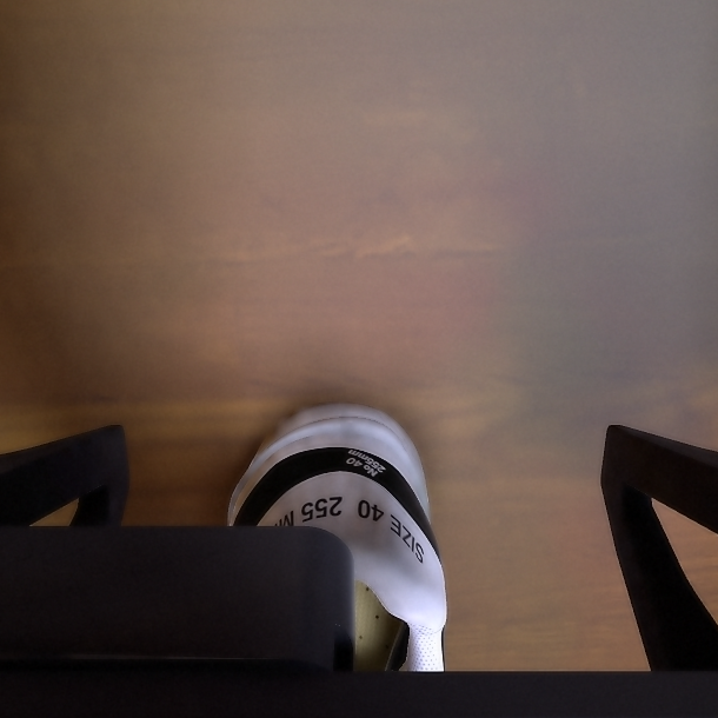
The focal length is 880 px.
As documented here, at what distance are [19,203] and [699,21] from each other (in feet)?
0.914

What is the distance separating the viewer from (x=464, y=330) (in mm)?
376

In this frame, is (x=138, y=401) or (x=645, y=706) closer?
(x=645, y=706)

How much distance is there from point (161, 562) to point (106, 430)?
0.078 m

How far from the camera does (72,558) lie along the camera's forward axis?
0.100 metres

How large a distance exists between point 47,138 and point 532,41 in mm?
195

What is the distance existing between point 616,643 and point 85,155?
32.4 cm

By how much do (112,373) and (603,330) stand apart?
0.211 meters

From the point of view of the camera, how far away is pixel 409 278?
0.369 m

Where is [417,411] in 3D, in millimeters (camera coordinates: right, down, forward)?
(26, 23, 386)

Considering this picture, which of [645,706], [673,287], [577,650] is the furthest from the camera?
[577,650]

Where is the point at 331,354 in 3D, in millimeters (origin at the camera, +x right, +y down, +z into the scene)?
(-12, -2, 379)

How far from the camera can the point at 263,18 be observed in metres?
0.341

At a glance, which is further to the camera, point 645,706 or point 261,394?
point 261,394

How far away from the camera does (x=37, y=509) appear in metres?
0.138

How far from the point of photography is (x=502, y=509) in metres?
0.400

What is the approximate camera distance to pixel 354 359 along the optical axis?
0.380 m

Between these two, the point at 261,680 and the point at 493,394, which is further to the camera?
the point at 493,394

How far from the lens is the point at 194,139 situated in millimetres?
354

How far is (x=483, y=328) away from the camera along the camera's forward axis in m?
0.376

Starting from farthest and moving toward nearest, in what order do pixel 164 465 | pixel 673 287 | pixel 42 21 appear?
pixel 164 465, pixel 673 287, pixel 42 21

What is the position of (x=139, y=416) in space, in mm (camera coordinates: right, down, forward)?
(-96, 25, 387)
